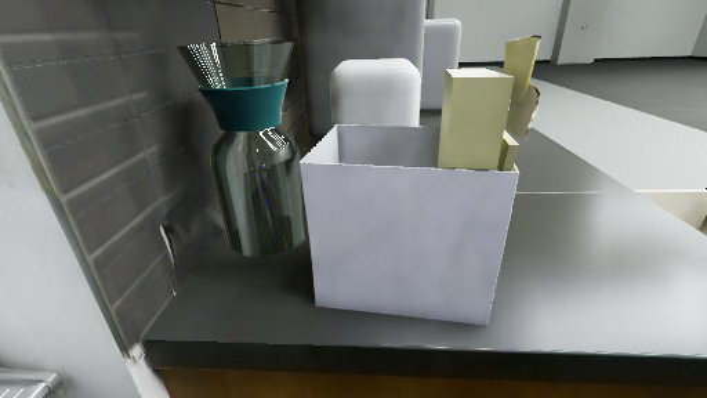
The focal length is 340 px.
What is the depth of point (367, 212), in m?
0.28
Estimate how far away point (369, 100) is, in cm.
55.2
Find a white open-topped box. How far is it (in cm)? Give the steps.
Position in the image: (359, 202)
Opposite edges: (305, 208), (507, 231)
Span in pixels = √((507 − 305)² + (231 − 208)²) = 203 px
Physical span ≈ 16.2 cm
Distance from the camera = focal length × physical span / span in pixels = 340 × 16.2 / 203 = 27.1 cm
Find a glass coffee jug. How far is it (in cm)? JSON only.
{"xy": [236, 87], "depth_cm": 32.6}
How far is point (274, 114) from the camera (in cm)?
36.4
